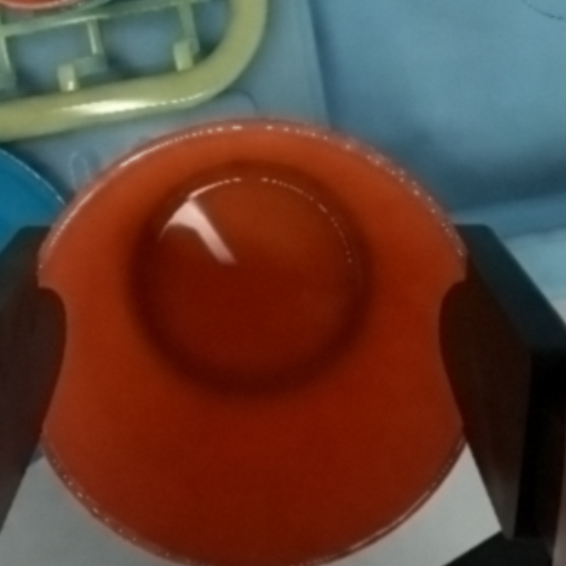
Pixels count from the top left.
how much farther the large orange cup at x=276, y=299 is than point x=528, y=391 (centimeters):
6.2
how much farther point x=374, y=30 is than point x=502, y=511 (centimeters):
17.6
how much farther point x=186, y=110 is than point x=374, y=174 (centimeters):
10.5
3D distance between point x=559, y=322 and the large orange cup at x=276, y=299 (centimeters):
6.4
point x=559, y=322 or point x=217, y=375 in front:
point x=559, y=322
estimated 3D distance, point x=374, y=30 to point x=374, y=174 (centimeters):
17.6
